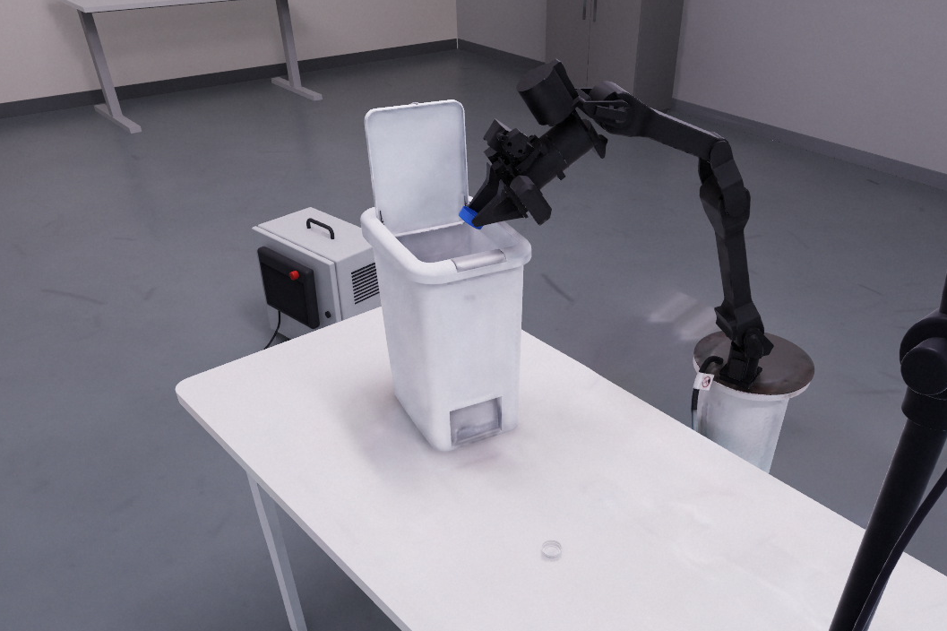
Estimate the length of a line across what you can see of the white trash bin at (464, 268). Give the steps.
True size ≈ 53.4 cm
Edge pixels: (418, 103), (486, 438)
Size in pixels = √((486 − 418)² + (438 − 103)²) = 342 px
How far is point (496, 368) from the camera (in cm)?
119.2
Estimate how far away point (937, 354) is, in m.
0.342
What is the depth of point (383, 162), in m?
1.123
